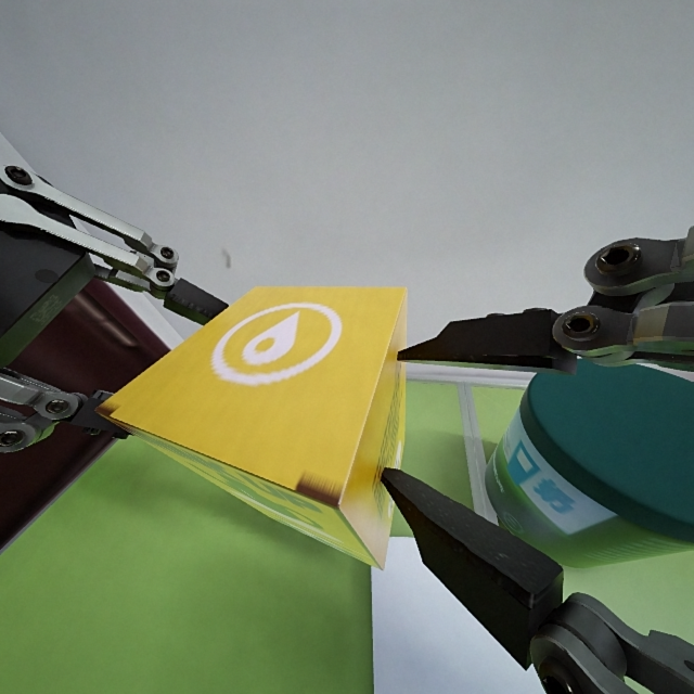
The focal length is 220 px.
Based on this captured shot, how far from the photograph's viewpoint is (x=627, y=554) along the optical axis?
0.135 meters

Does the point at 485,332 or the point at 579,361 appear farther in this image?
the point at 579,361

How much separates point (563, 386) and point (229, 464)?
20.3 cm

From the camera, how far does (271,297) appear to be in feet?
0.404

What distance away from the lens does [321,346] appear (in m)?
0.083

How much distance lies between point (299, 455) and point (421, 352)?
0.185 feet

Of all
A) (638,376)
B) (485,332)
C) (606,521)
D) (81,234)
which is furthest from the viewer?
(638,376)

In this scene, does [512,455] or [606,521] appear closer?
[606,521]

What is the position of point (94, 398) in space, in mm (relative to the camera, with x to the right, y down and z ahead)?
(-106, 22, 91)

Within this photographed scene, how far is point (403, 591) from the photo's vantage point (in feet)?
0.573

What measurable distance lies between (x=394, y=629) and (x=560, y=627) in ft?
0.642

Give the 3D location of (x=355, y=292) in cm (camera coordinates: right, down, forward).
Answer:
(0.4, -2.8, 11.1)

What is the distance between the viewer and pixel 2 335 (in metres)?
0.078

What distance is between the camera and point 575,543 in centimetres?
15.2

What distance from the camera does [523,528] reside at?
0.189 metres

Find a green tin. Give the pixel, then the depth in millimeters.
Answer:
(537, 487), 153 millimeters

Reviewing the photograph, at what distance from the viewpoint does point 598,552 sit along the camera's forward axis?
0.146 meters

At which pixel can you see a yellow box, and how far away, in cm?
[290,370], 7.6 cm
